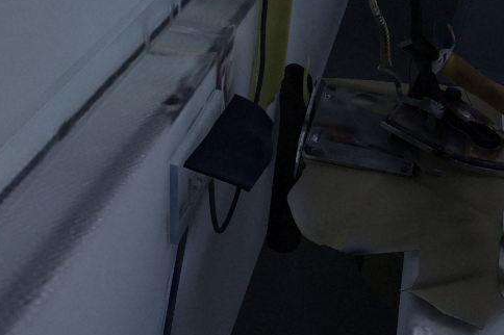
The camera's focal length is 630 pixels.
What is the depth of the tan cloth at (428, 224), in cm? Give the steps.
Physical size ≈ 28.4 cm
Opposite edges: (303, 169), (499, 256)
Apparent size = sqrt((499 - 303)^2 + (256 - 169)^2) = 214 px
Distance = focal length * physical size / apparent size = 630 * 28.4 / 214 = 83.6 cm
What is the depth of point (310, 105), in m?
1.00
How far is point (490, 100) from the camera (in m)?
0.85
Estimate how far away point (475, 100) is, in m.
1.06
